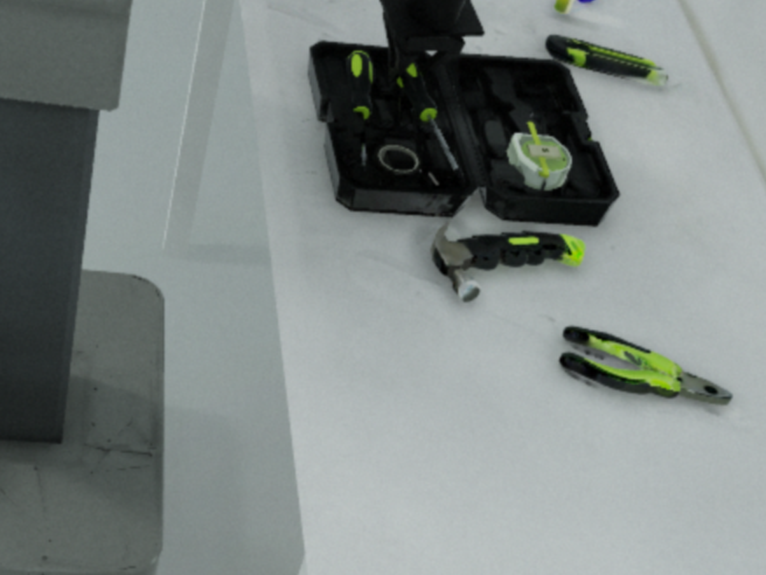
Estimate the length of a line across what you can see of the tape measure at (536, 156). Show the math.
Real size ≈ 7.5 cm
Endpoints: (514, 134), (563, 183)
Size in pixels = sqrt((563 - 514)^2 + (183 - 134)^2) = 69 px
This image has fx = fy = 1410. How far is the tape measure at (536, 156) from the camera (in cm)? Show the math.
Distance from the camera = focal length * real size / size in pixels = 1410 * 7.5 / 69 = 153.3 cm
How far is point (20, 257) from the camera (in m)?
1.51
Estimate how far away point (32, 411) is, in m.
1.70
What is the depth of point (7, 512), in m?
1.66
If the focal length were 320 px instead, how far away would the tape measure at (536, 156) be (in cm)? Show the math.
Distance from the camera = focal length * real size / size in pixels = 320 * 7.5 / 69 = 34.8 cm
